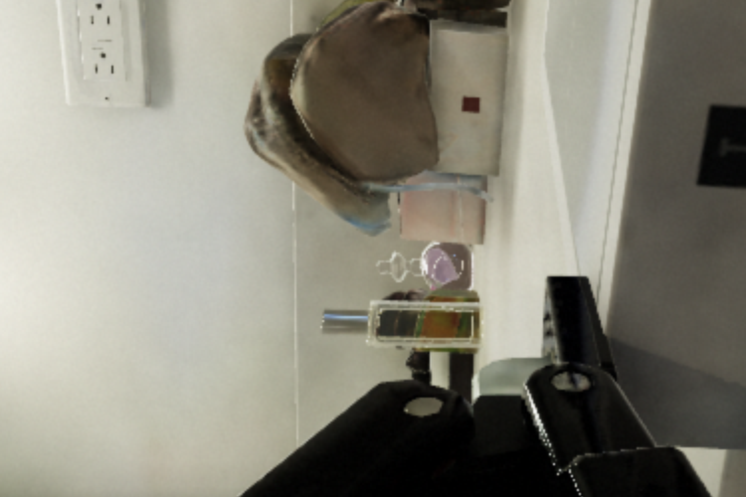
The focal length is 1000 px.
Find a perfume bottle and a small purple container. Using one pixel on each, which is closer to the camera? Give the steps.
Perfume bottle: pixel (382, 319), depth ~ 72.3 cm
Small purple container: pixel (438, 263), depth ~ 82.1 cm
Depths: 72.3 < 82.1
Closer to the camera: perfume bottle
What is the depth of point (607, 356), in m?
0.135
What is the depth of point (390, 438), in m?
0.110
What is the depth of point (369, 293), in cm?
88.1
